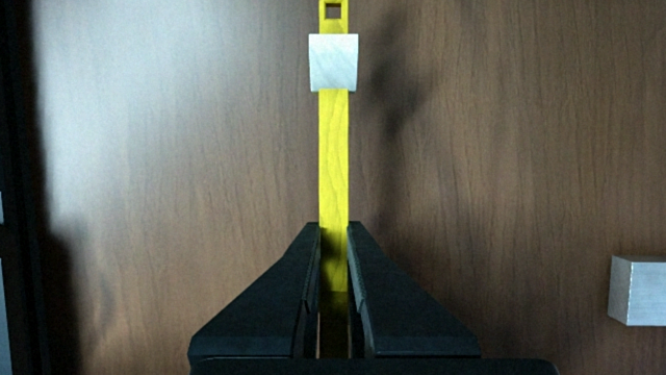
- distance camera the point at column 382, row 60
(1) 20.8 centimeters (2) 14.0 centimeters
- 1
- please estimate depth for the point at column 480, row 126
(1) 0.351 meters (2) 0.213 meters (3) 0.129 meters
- 2
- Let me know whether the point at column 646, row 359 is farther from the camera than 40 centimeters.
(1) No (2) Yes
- 1
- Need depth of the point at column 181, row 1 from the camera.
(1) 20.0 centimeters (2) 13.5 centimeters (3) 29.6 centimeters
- 1
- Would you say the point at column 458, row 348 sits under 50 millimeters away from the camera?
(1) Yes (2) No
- 2
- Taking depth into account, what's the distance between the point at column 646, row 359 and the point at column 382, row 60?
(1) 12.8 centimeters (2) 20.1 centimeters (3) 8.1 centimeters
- 2
